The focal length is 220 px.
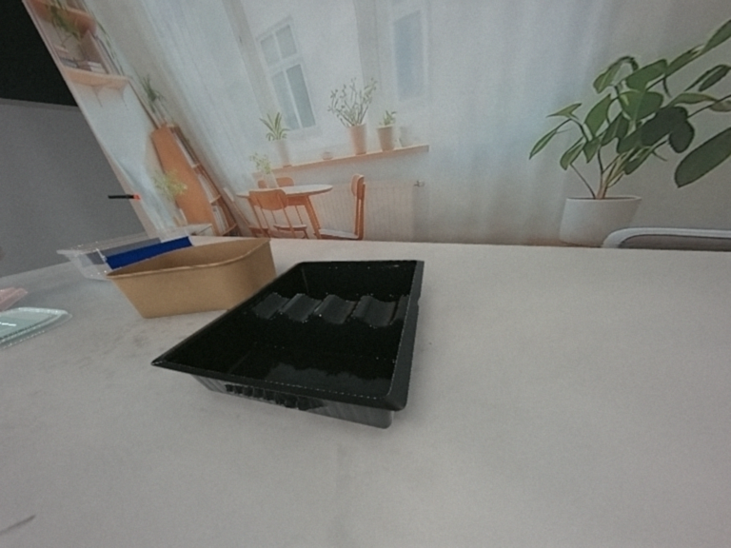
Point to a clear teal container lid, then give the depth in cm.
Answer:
(29, 322), 27.1 cm

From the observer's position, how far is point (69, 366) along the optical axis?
194 millimetres

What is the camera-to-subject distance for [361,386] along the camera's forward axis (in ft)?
0.442

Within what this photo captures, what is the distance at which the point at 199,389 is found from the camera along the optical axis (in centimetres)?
15.0

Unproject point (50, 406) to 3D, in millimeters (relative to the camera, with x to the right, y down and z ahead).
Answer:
(-223, 94, 154)

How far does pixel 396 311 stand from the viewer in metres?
0.151

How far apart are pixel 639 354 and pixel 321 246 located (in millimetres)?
431

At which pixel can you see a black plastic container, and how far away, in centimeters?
(323, 349), 16.5 centimeters

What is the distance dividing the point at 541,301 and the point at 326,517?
21.1cm

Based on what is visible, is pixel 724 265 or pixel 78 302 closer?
pixel 724 265

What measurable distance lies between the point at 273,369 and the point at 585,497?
16.7cm

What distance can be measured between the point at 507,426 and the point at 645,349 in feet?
0.361

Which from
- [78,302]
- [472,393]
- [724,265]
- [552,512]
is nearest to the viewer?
[552,512]

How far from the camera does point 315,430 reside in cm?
11.5

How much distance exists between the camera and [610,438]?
0.312 feet

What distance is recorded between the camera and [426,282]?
251mm

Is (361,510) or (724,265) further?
(724,265)

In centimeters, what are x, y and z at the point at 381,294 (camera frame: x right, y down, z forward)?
(1.7, 2.2, 23.2)

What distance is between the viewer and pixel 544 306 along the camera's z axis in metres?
0.183
